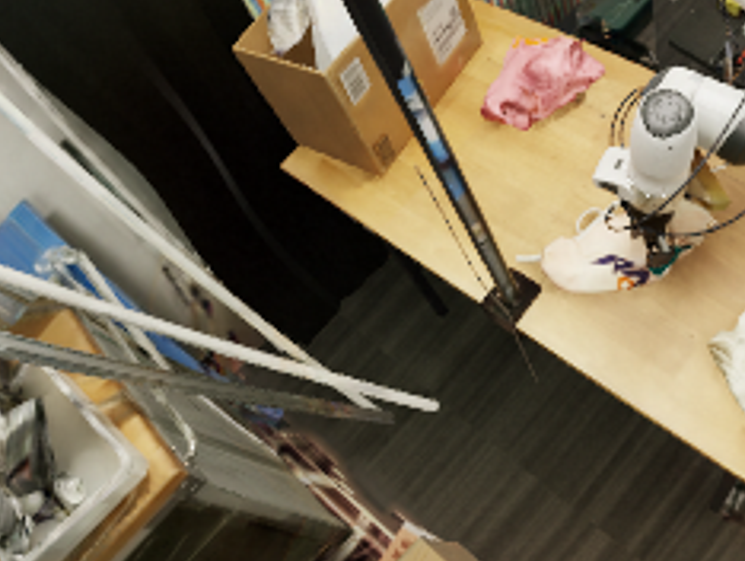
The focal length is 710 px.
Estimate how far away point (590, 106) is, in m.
1.368
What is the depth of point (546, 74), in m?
1.345
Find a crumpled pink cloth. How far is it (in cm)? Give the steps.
Position in the image: (565, 65)
Endpoints: (481, 116), (584, 38)
Size in pixels = √((584 − 481)² + (116 − 38)²) = 129 px
True size ≈ 26.2 cm
Distance from the camera = focal length × true size ÷ size in pixels = 710 × 26.2 ÷ 129 = 144.2 cm
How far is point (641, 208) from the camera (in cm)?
97.3
